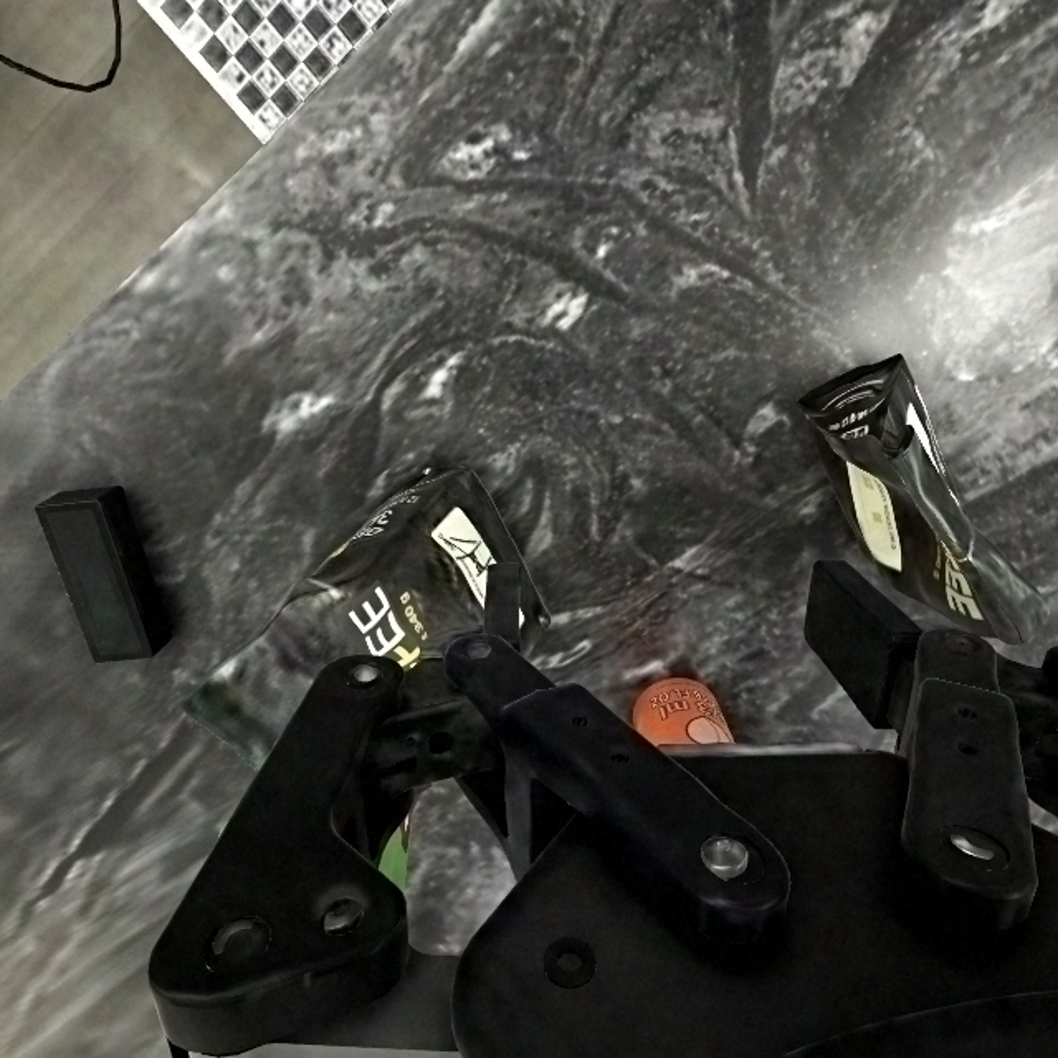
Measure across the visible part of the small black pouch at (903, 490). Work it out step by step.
Real size ≈ 17.9 cm
Opposite edges: (837, 377), (989, 637)
Size in the image = √((989 - 837)² + (637 - 377)²) = 301 px
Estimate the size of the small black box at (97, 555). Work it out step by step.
Real size ≈ 12.3 cm
Opposite edges: (76, 490), (132, 659)
Size in the image = √((132 - 76)² + (659 - 490)²) = 178 px
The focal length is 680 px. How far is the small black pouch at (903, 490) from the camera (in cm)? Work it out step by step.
Distance = focal length · real size / size in the image = 680 · 17.9 / 301 = 40.4 cm
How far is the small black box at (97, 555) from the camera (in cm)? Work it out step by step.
Distance = focal length · real size / size in the image = 680 · 12.3 / 178 = 47.0 cm
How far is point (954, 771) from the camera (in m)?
0.082
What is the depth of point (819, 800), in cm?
8.7
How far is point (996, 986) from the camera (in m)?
0.064
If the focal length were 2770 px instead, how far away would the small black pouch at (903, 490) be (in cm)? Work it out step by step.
Distance = focal length · real size / size in the image = 2770 · 17.9 / 301 = 164.7 cm
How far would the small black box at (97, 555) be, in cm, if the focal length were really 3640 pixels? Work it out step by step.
Distance = focal length · real size / size in the image = 3640 · 12.3 / 178 = 251.5 cm
